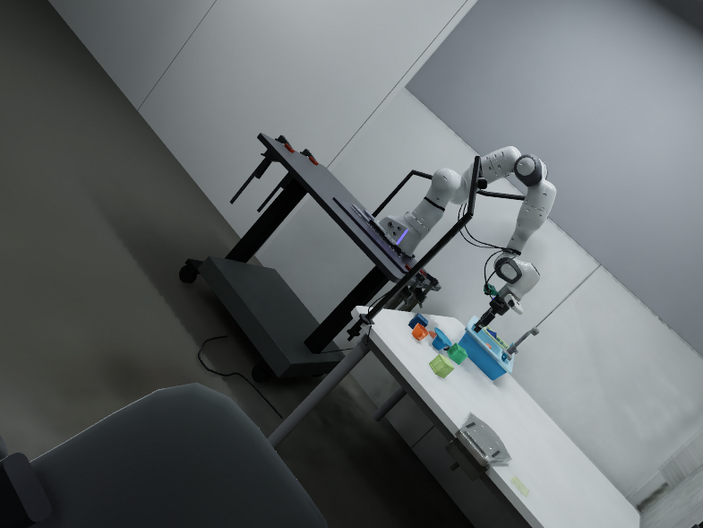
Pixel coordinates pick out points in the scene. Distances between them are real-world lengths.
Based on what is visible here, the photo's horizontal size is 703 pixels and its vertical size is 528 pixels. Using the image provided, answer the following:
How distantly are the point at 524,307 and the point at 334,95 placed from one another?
1.673 m

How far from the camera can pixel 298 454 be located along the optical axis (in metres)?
2.331

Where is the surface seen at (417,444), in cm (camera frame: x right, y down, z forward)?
(35.0, 94.4, 308.2)

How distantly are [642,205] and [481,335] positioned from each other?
0.956 m

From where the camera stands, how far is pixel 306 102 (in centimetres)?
366.1

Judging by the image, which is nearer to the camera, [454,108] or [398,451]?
[398,451]

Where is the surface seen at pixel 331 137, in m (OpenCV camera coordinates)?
(-0.111, -0.739, 3.550)

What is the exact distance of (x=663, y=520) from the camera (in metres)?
2.200

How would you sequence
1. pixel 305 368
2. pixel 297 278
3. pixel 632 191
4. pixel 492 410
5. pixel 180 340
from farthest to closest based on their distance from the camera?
pixel 297 278 → pixel 632 191 → pixel 305 368 → pixel 180 340 → pixel 492 410

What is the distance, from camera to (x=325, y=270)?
11.358 feet

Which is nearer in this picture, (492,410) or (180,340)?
(492,410)

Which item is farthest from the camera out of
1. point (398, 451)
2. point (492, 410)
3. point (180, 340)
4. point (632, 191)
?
point (398, 451)

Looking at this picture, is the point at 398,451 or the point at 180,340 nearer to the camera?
the point at 180,340

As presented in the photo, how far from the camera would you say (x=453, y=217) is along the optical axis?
314.4 cm

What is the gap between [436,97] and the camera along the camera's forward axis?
3.266 m

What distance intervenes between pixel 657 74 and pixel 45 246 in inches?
107.59

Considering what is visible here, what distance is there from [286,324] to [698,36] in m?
2.290

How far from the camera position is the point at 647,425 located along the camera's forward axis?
2.603 metres

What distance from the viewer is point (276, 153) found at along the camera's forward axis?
2.518m

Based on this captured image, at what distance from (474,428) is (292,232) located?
204.3 centimetres

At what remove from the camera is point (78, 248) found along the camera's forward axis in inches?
94.31

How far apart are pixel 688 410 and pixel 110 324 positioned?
7.876ft

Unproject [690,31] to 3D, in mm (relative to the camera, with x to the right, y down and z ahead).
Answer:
(1556, -1062, 2723)
